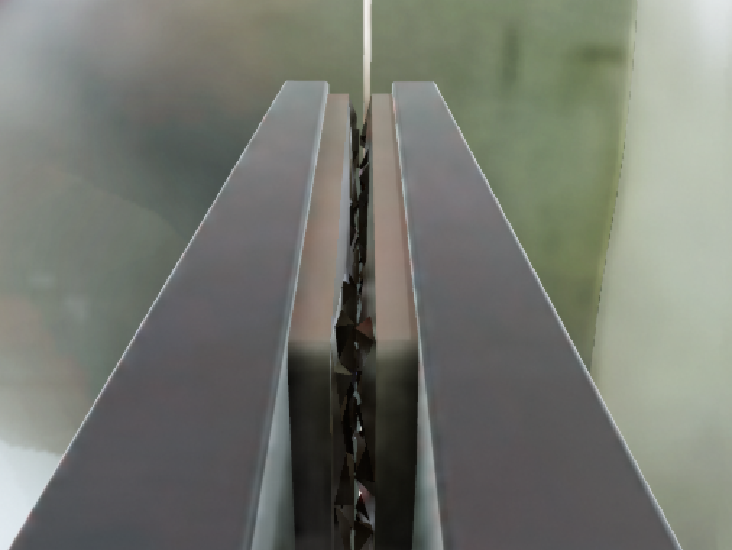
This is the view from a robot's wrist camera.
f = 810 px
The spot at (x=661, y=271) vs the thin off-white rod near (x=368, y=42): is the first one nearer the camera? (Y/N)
N
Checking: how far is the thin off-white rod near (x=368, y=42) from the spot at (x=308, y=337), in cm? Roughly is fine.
roughly 4 cm
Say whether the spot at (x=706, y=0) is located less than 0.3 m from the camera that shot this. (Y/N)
Y
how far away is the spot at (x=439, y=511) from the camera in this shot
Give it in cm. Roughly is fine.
Somewhere near 3 cm.
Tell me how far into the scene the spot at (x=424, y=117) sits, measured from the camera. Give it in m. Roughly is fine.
It's about 0.07 m away.
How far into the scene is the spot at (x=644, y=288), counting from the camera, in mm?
Depth: 129 mm.
